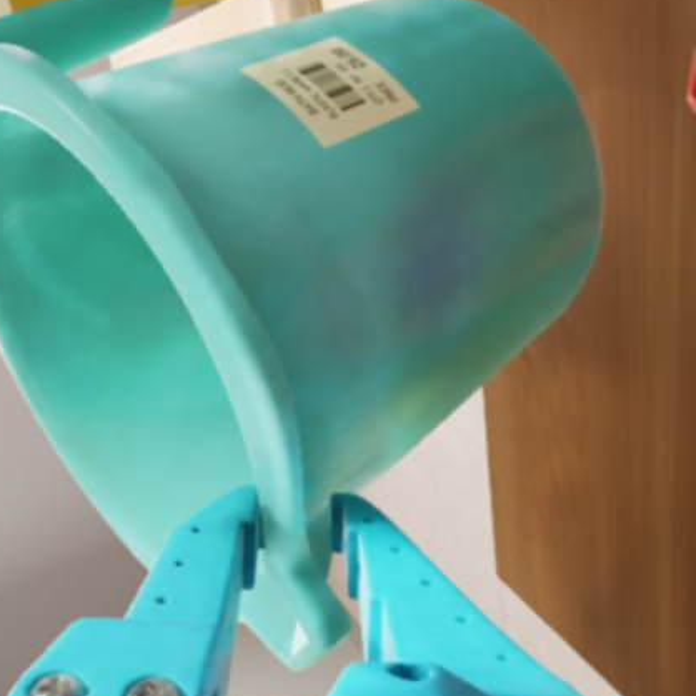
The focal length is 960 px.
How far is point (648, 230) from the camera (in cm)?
44.1
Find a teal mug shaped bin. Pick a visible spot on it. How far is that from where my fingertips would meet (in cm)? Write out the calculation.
Where the fingertips would meet: pixel (242, 501), depth: about 17.8 cm
Teal mug shaped bin: pixel (455, 165), depth: about 18.9 cm
Ahead = object depth - fingertip depth = 18.9 - 17.8 = 1.1 cm
Right of the fingertips: about 4.2 cm
Down from the fingertips: about -6.5 cm
Straight-line distance = sqrt(ahead^2 + right^2 + down^2) = sqrt(1.1^2 + 4.2^2 + (-6.5)^2) = 7.8 cm
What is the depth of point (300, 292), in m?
0.164
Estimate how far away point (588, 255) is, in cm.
22.4
